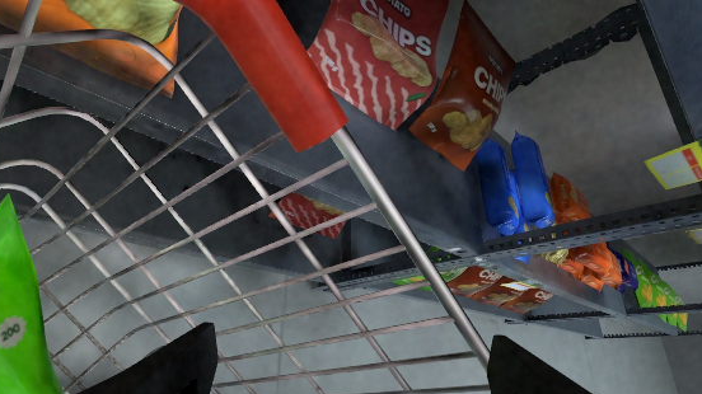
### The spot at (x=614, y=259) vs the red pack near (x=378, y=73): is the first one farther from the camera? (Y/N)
Y

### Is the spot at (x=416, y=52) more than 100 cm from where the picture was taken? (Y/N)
N

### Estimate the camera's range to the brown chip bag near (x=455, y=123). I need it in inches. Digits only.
26.4

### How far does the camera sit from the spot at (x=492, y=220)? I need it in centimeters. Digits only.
84.7

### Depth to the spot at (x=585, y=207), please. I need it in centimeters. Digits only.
114.5

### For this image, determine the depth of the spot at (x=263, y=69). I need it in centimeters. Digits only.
14.4

